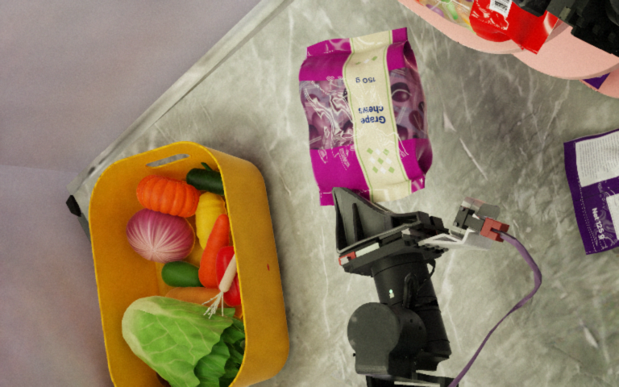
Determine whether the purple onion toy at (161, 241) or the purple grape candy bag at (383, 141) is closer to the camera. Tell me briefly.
The purple grape candy bag is closer.
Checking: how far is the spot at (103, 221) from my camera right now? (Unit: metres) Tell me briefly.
Estimated at 1.89m.
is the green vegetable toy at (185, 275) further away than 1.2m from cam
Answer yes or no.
yes
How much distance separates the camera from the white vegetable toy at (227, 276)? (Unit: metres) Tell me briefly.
Roughly 1.80m from the viewpoint.
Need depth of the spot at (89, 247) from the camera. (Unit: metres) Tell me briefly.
Somewhere near 2.02m.
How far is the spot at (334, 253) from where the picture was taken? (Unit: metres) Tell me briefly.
It's about 1.81m away.
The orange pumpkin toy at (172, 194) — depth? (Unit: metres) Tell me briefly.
Estimated at 1.86m.
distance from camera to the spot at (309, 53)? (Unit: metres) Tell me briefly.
It's 1.57m away.
